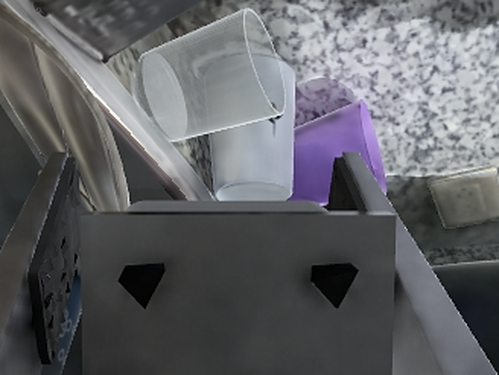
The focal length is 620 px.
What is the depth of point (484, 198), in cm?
73.1
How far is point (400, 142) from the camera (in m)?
0.669
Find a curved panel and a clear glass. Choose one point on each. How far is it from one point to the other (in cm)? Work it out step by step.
Curved panel: pixel (63, 116), depth ≈ 25.4 cm
Clear glass: pixel (209, 73), depth ≈ 44.2 cm
Gap across the image ≈ 7.7 cm
Depth gap = 44.2 - 25.4 = 18.8 cm
Straight-line distance = √(gap across the image² + depth gap²) = √(7.7² + 18.8²) = 20.3 cm
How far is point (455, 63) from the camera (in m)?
0.574
